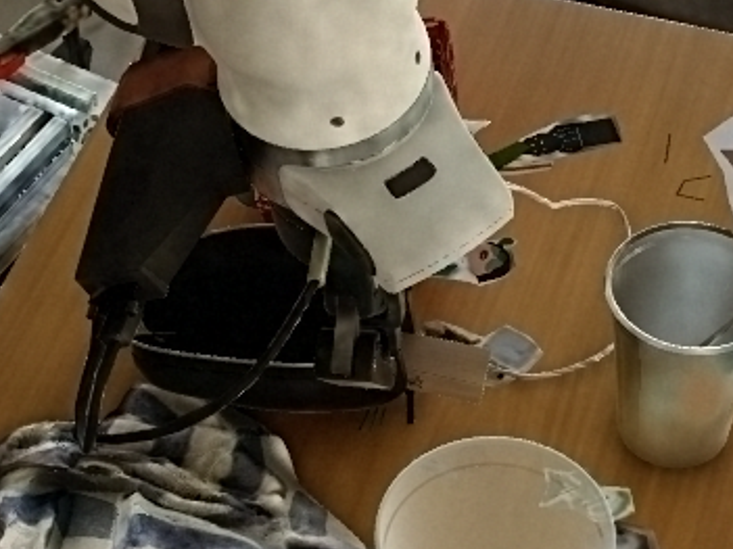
[request] Is the surface at [713, 199] located more distant from the camera compared to the translucent plastic bin @ [535, 531]? True or false?
[reply] True
[request] I want the one farther from the camera, the surface at [700, 435] or the surface at [560, 157].
[reply] surface at [560, 157]
[request] Quick one: the surface at [270, 30] or the surface at [176, 408], which is farther out from the camera?
[reply] surface at [176, 408]
[request] camera to the surface at [303, 126] distance pls
Use cm. Number only.
[reply] 83.7
[request] Estimate the camera's range to the surface at [207, 489]. Use cm. Number only.
[reply] 119.4
[request] I'd like to know the distance between the translucent plastic bin @ [535, 531] and the surface at [176, 408]. Use cm. Number only.
[reply] 25.2
